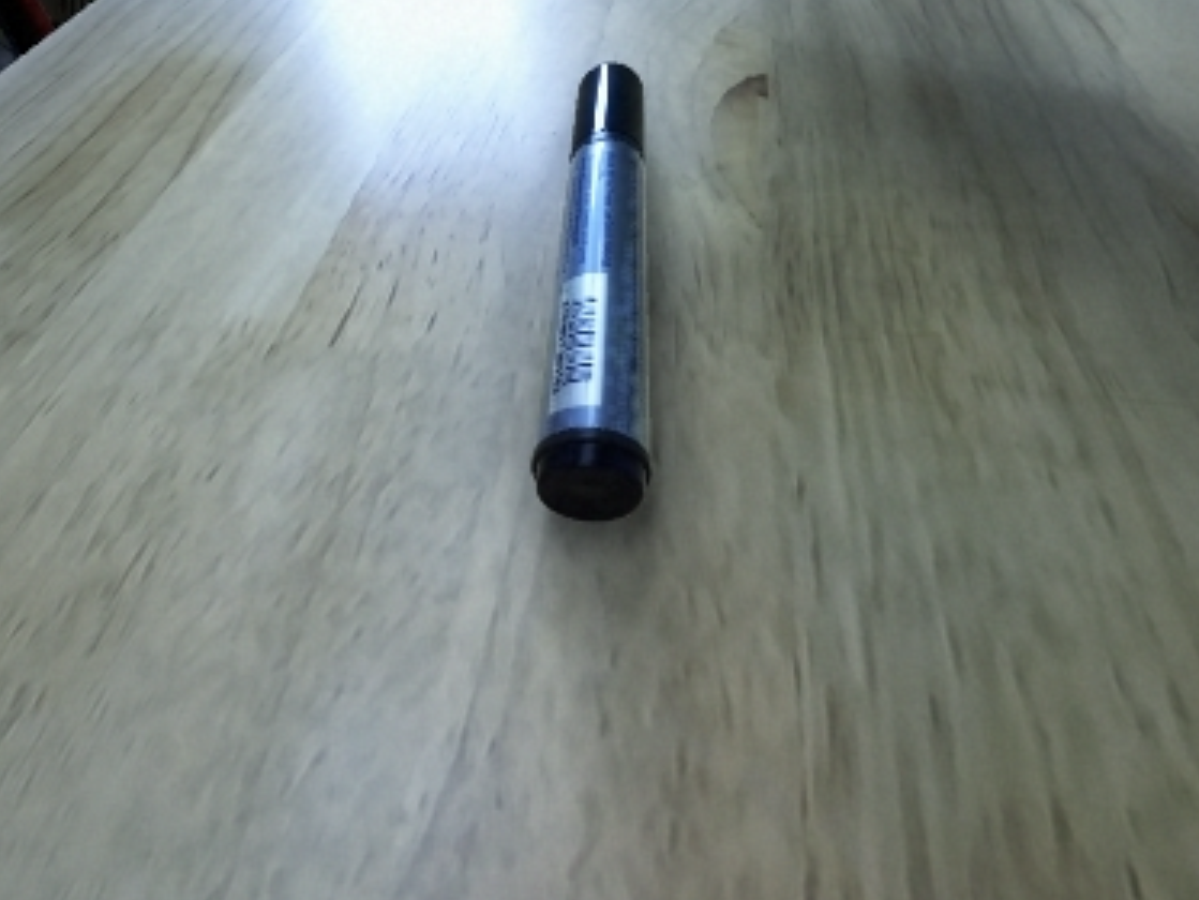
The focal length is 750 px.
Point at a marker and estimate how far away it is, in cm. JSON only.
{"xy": [589, 458], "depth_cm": 11.0}
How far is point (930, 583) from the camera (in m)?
0.115
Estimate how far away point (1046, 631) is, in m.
0.110
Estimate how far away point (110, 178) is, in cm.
19.8
